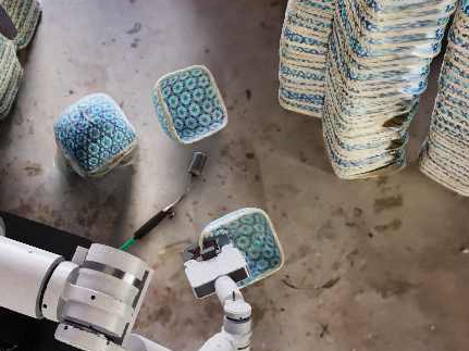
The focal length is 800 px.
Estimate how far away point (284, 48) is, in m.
2.349
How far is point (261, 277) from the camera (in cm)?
232.1
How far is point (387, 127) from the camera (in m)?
2.237
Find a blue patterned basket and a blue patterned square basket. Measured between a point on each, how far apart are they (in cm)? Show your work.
Blue patterned basket: at (114, 130), depth ≈ 239.6 cm
Blue patterned square basket: at (195, 89), depth ≈ 255.1 cm
Difference in the image plane ≈ 27.5 cm
Depth difference = 255.1 - 239.6 = 15.5 cm
Total distance = √(difference in the image plane² + depth difference²) = √(27.5² + 15.5²) = 31.6 cm
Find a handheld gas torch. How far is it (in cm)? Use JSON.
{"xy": [198, 171], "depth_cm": 246.7}
